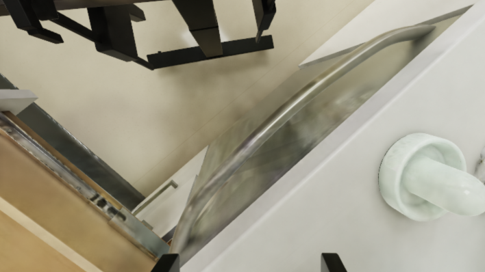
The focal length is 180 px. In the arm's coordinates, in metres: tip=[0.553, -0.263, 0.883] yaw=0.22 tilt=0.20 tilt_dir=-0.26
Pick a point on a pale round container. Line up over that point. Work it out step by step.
Pale round container: at (415, 173)
Going straight down, the gripper lands at: (230, 104)
Gap right in the image ≈ 0.195 m
Gap up in the image ≈ -0.012 m
Image right, in the arm's axes = (cos(yaw), sin(yaw)) = (cos(0.22), sin(0.22)) = (0.976, 0.218)
Image up, in the arm's axes = (-sin(yaw), cos(yaw)) = (-0.218, 0.976)
Move = gap right × image right + gap up × image up = 0.195 × (0.976, 0.218) + (-0.012) × (-0.218, 0.976) = (0.193, 0.031) m
New position = tip + move = (0.553, -0.263) + (0.193, 0.031) = (0.746, -0.232) m
Distance to move = √(0.193² + 0.031²) = 0.195 m
Already lined up (within 0.02 m)? 0.195 ≥ 0.02, so no
